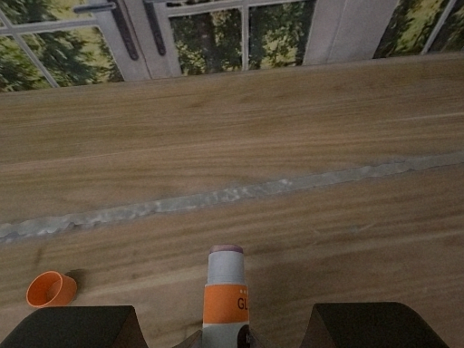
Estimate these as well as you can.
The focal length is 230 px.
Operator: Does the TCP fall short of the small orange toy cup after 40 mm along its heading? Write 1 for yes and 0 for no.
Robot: 1
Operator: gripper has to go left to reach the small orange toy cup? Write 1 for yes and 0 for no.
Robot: 1
